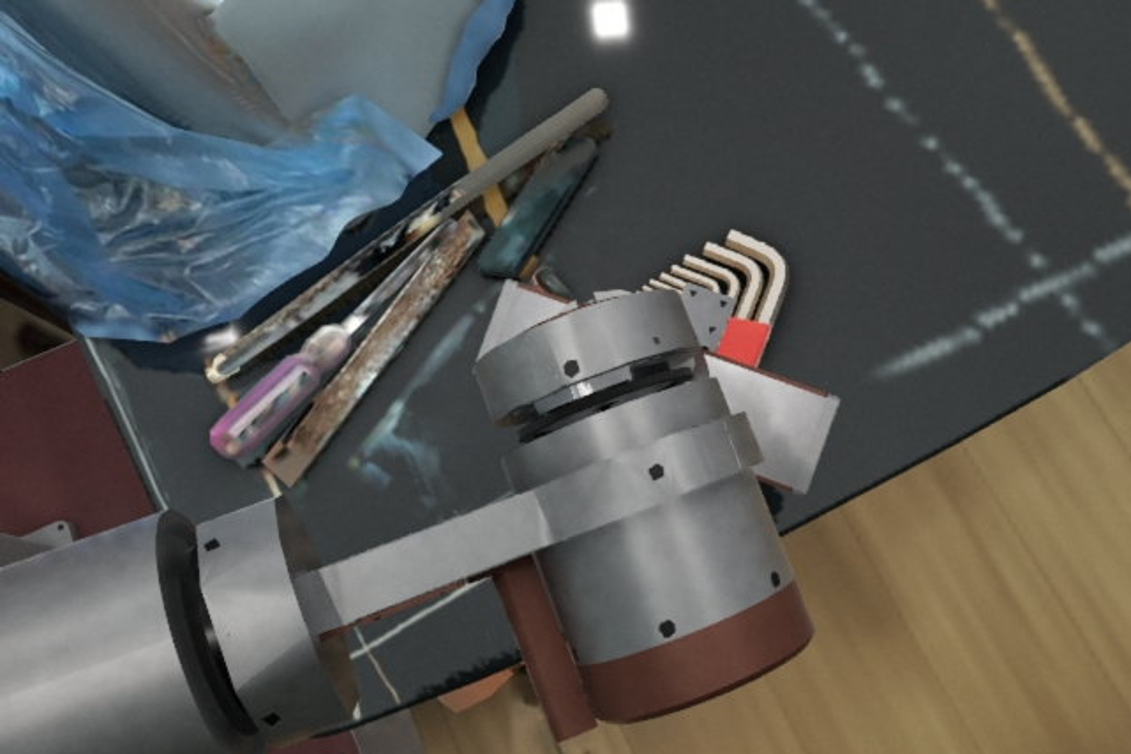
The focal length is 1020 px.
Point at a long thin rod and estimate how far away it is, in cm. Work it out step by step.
Location: (503, 168)
Endpoints: (208, 375), (603, 93)
Size in the image = √((603 − 208)² + (375 − 93)²) = 485 px
Physical size ≈ 30.2 cm
Distance from the camera = focal length × physical size / size in the image = 1020 × 30.2 / 485 = 63.5 cm
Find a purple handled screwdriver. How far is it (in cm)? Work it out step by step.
Location: (246, 417)
Endpoints: (217, 451), (456, 227)
Size in the image = √((456 − 217)² + (451 − 227)²) = 328 px
Physical size ≈ 19.5 cm
Distance from the camera = focal length × physical size / size in the image = 1020 × 19.5 / 328 = 60.6 cm
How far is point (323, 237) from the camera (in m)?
0.605
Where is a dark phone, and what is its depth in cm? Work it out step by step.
Location: (530, 226)
Endpoints: (493, 275), (581, 136)
Size in the image = √((581 − 493)² + (275 − 136)²) = 165 px
Physical size ≈ 11.1 cm
Distance from the camera = focal length × physical size / size in the image = 1020 × 11.1 / 165 = 68.6 cm
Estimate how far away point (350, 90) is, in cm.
58.9
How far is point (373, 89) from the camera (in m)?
0.607
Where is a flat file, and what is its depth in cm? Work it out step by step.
Location: (290, 470)
Endpoints: (277, 475), (474, 217)
Size in the image = √((474 − 277)² + (475 − 217)²) = 325 px
Physical size ≈ 20.0 cm
Distance from the camera = focal length × physical size / size in the image = 1020 × 20.0 / 325 = 62.8 cm
